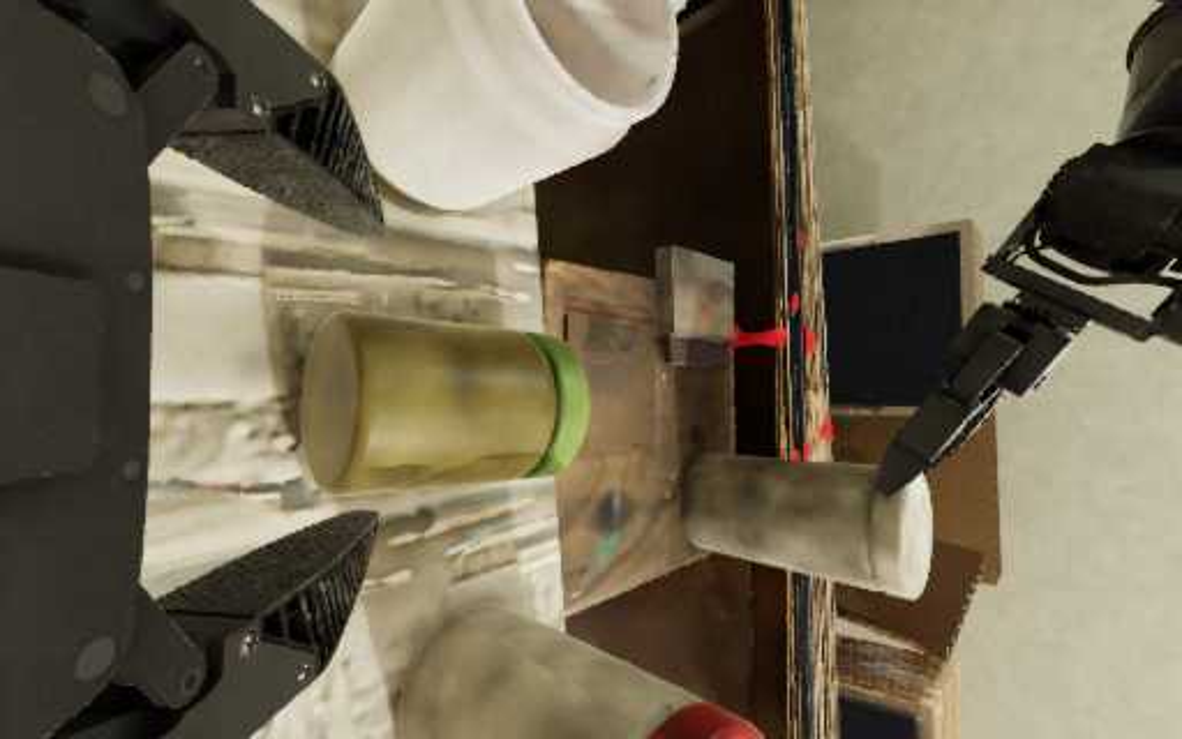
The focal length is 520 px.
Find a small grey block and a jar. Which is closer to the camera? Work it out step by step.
Small grey block: pixel (686, 315), depth ≈ 51.3 cm
Jar: pixel (892, 555), depth ≈ 39.5 cm
Depths: 39.5 < 51.3
Answer: jar
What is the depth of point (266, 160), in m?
0.121
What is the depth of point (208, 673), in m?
0.100
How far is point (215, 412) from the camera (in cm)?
22.9
